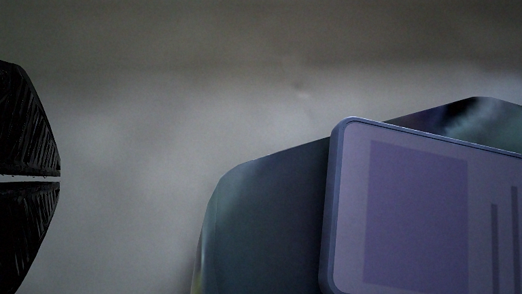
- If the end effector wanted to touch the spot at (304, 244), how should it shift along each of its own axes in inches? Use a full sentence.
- The end effector reaches the spot at (304, 244) with its fingertips after moving 3.3 in right, 1.0 in down and 2.1 in forward.
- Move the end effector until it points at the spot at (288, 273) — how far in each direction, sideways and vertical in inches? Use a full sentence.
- In the wrist camera view, aligning the jaws with the spot at (288, 273) takes a move of 3.0 in right and 1.5 in down.
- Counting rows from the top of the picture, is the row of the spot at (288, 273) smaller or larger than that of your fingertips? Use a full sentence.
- The row number is larger for the spot at (288, 273).
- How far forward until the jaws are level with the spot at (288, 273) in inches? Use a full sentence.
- In the pointing direction, the distance still to close between the jaws and the spot at (288, 273) is 1.8 in.
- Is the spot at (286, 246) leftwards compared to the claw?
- no
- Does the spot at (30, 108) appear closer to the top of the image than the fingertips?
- Yes.
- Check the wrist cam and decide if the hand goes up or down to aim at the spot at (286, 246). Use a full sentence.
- As shown by the wrist cam, the gripper reaches the spot at (286, 246) in aim by moving down.
